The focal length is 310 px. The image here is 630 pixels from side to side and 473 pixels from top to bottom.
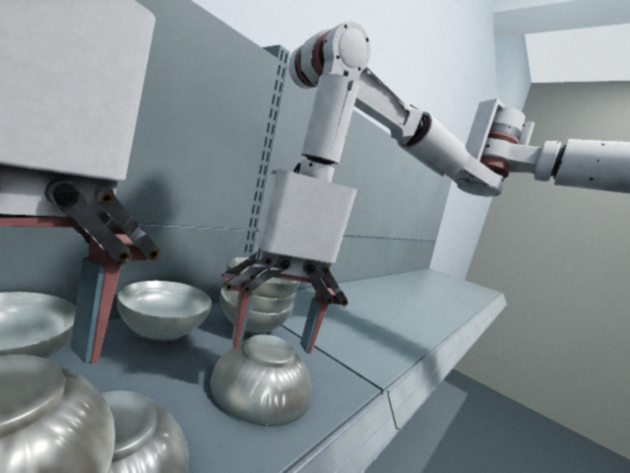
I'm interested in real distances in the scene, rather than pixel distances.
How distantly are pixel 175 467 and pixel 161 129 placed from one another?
378 millimetres

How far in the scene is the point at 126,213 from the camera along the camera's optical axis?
0.17 meters

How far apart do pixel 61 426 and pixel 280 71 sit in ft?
1.83

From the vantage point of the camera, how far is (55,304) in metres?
0.33

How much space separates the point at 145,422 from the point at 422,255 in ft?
4.47

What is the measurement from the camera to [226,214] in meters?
0.53

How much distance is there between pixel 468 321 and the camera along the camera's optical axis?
0.85 meters

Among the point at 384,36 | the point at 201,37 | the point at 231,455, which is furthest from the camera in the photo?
the point at 384,36

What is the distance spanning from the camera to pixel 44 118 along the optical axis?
0.388 feet

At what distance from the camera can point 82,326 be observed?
17.4cm

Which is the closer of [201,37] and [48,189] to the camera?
[48,189]

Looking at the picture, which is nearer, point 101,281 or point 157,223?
point 101,281

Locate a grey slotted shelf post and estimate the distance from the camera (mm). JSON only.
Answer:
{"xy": [275, 49], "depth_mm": 542}

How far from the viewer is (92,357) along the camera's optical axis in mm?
175

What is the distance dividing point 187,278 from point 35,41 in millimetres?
420

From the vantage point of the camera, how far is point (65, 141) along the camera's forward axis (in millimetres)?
126

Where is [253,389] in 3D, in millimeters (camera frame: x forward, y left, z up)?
(307, 62, -152)

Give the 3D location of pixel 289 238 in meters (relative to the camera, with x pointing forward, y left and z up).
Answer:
(0.308, 0.026, -0.002)
